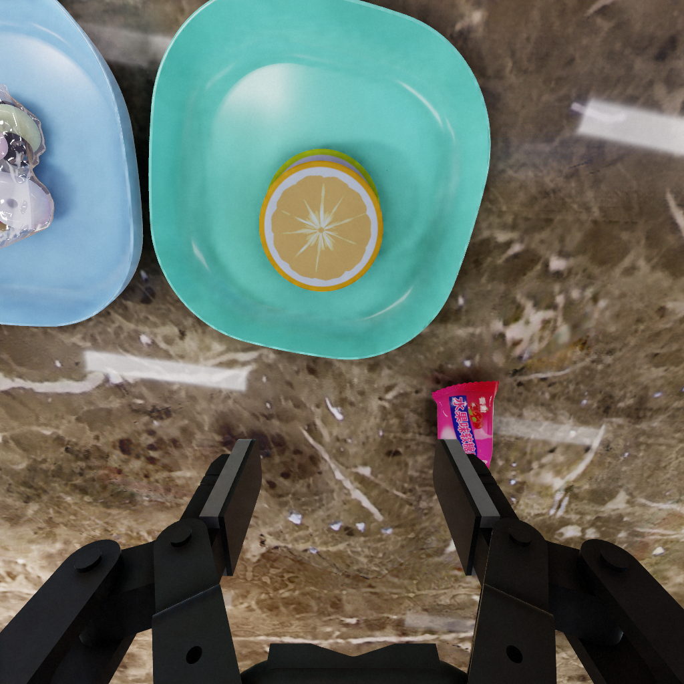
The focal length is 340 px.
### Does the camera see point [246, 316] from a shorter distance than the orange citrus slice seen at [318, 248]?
No.

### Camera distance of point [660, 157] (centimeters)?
15.3 centimeters.

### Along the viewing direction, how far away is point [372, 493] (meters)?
0.218 meters.

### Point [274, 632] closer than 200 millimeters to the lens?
No.

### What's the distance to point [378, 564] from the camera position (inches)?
9.4 inches.

